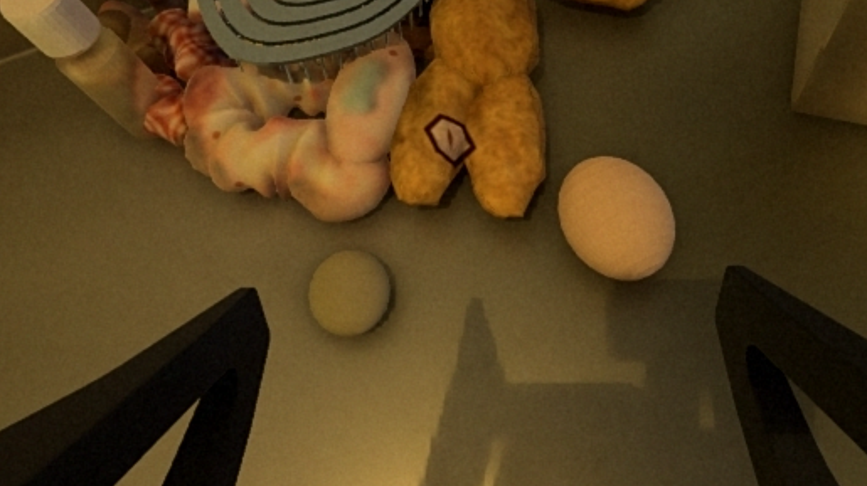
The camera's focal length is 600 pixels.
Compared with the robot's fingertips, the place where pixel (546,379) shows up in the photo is lower.
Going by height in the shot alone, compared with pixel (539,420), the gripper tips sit higher.
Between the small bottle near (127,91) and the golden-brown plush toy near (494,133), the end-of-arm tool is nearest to the golden-brown plush toy.
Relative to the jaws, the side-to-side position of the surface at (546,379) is 0.02 metres right.
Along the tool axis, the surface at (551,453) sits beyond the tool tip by 0.05 metres.
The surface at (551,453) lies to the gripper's right.
